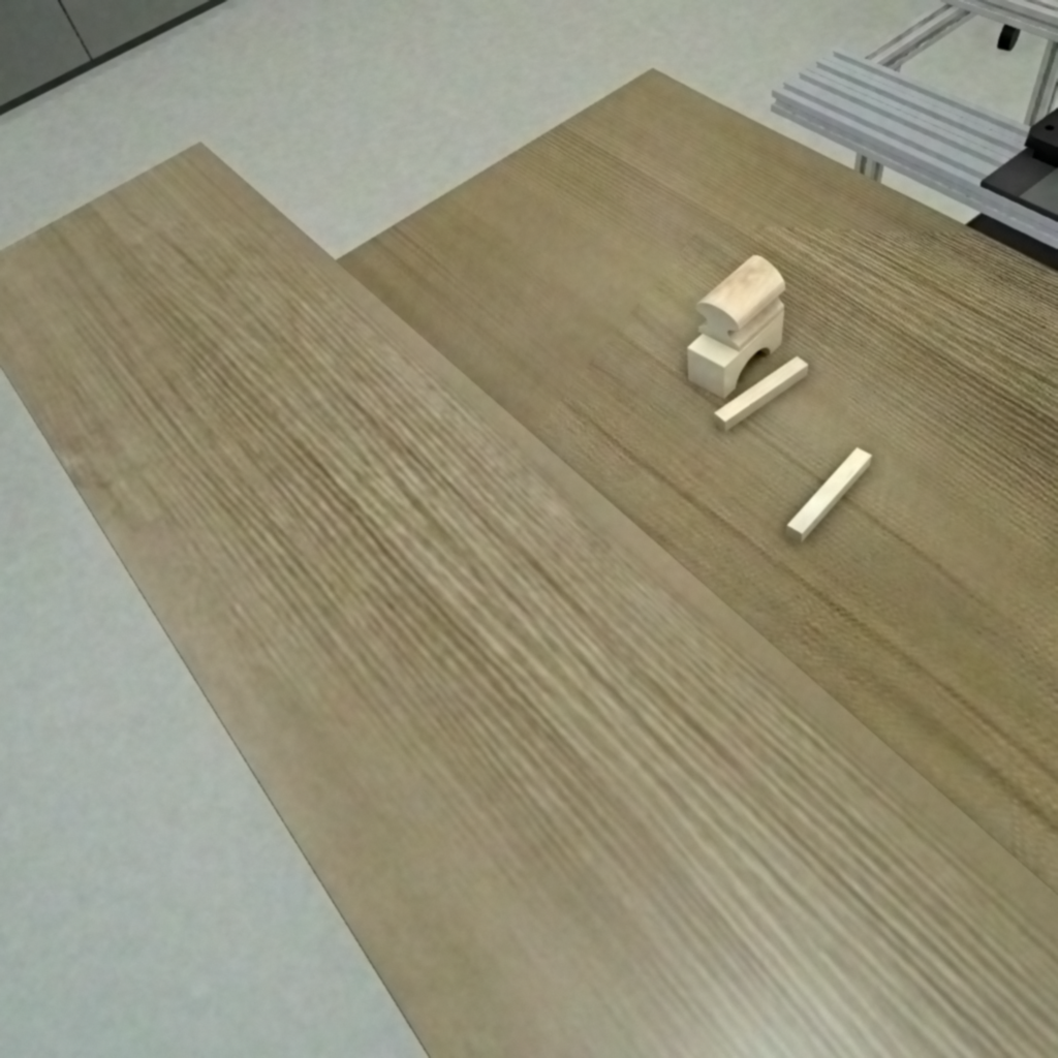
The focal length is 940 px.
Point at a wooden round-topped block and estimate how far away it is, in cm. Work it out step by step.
Position in the image: (730, 301)
Edge pixels: (708, 336), (779, 272)
Size in the image = sqrt((779 - 708)**2 + (336 - 272)**2) = 96 px
Real size ~ 5.6 cm
Distance from the camera = focal length * real size / size in the image = 940 * 5.6 / 96 = 54.8 cm
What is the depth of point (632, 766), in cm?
33.6
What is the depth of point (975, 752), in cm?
45.0
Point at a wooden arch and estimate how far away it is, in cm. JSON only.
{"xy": [714, 356], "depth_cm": 58.1}
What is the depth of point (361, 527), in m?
0.416
